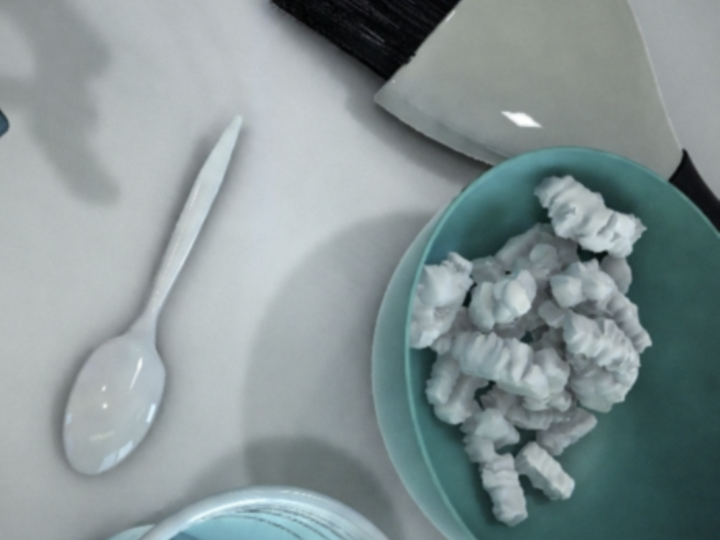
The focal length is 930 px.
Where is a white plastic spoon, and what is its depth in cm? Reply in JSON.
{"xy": [104, 411], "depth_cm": 32.0}
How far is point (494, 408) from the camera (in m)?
0.377
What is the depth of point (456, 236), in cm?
39.1
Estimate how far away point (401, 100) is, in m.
0.387
